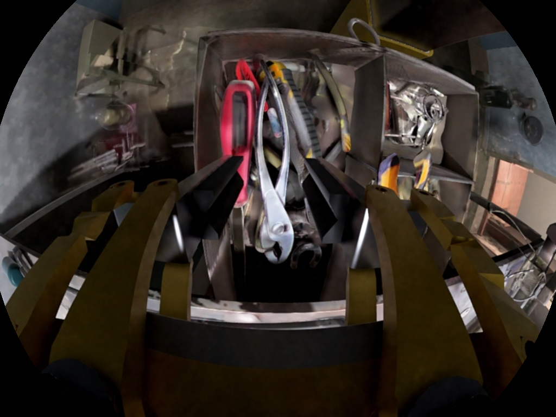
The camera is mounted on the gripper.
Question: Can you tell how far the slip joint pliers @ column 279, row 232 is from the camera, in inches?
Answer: 8.0 in

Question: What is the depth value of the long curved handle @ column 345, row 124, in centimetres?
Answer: 17.6 cm

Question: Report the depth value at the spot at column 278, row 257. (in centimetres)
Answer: 26.3 cm

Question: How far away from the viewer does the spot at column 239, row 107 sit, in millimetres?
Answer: 142 mm

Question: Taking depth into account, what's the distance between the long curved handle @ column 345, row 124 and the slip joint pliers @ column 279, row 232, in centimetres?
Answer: 12.7 cm

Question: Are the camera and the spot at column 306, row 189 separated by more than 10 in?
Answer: no

